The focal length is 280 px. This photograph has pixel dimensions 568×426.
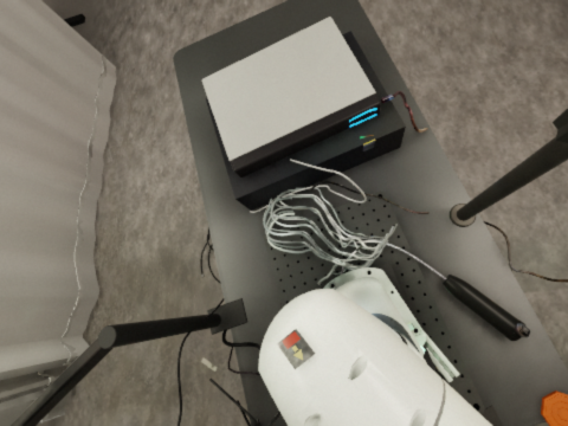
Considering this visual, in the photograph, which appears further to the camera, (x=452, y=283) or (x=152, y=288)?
(x=152, y=288)

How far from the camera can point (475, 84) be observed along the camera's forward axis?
1.514 meters

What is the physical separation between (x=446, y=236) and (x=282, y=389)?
1.704 feet

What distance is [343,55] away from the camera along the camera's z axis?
60.5cm

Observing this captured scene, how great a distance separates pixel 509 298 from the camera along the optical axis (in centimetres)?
51.3

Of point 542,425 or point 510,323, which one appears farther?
point 542,425

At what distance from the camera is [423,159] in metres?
0.633

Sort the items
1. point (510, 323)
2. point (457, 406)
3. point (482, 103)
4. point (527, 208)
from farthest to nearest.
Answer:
point (482, 103) → point (527, 208) → point (510, 323) → point (457, 406)

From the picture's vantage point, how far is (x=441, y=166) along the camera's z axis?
0.616 meters

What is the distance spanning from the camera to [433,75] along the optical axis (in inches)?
63.14

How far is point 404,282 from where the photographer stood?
0.561 m

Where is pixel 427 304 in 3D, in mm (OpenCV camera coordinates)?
(290, 184, 537)

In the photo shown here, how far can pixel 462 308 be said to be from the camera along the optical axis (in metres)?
0.532

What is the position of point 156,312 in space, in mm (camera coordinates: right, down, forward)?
(-719, 574, 1673)

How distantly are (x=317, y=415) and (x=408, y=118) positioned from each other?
67.2 centimetres

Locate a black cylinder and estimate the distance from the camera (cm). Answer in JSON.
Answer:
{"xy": [454, 284], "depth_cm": 51.5}

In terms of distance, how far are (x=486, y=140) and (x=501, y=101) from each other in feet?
0.841

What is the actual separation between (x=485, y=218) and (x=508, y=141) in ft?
1.470

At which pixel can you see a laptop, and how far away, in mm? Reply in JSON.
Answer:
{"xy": [283, 111], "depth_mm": 607}
